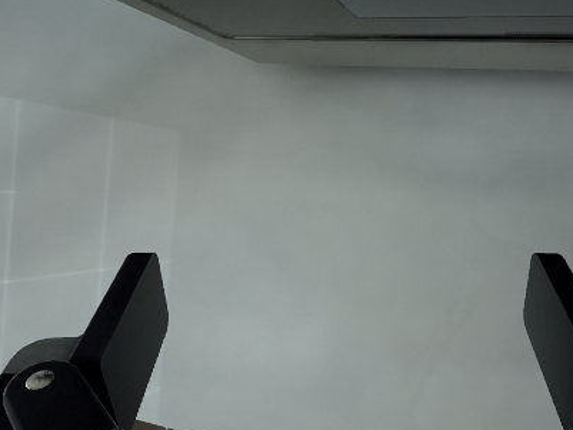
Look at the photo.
Please tell me the depth of the spot at pixel <173, 359> as seen from the camera. (in millimetres) Use a full sentence. Relative to the camera, the spot at pixel <173, 359> sits at a depth of 449 millimeters.
farther from camera: the spot at pixel <119, 157> or the spot at pixel <425, 189>? Use a full sentence. Between the spot at pixel <119, 157> and the spot at pixel <425, 189>, the more distant from the lens is the spot at pixel <119, 157>.
Is distance camera to the spot at pixel <85, 80> smaller than 240 millimeters? Reply YES or NO. NO.
how far away is the spot at pixel <20, 57> from the camera in this shot
(in millimetres) Use a full sentence. The photo places the spot at pixel <20, 57> at a depth of 509 millimeters.
Checking: how far is the spot at pixel <236, 42> from my camera right now? (in millimetres) Use a full sentence. Relative to the camera, the spot at pixel <236, 42> sits at a depth of 334 millimeters.
how far away is the spot at pixel <343, 45> from the camera in this shot
(in millimetres) Use a full sentence. Measured from the camera, the spot at pixel <343, 45> is 311 millimeters away.
Estimate, in the real 3D scene, the distance from the spot at pixel <236, 42> to the spot at pixel <119, 157>. (in millimetres) Use a full sentence. Between the spot at pixel <236, 42> and the spot at pixel <119, 157>, the distance is 173 millimeters.
